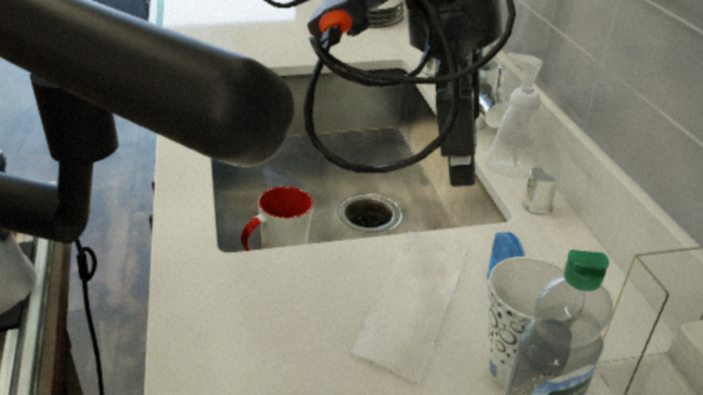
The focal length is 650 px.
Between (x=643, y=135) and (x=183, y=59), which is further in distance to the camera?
(x=643, y=135)

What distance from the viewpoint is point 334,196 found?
1.248 m

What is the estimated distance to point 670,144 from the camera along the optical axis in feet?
2.457

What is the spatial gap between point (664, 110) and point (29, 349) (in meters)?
0.810

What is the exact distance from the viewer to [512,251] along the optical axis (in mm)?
742

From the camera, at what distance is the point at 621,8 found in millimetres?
811

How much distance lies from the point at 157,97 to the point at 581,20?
2.743ft

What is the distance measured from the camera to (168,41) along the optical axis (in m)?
0.183

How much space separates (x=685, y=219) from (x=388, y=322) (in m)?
0.352

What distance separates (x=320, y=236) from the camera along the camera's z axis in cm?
114.6

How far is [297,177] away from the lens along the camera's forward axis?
129.1 cm

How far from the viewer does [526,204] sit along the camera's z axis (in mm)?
936

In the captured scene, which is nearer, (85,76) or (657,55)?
(85,76)

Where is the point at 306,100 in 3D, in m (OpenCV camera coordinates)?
(-0.029, -0.063, 0.420)

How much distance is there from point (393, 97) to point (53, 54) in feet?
4.046

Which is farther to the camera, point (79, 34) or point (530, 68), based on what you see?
point (530, 68)

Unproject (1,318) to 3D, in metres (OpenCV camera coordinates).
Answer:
(-0.447, 0.155, 0.823)
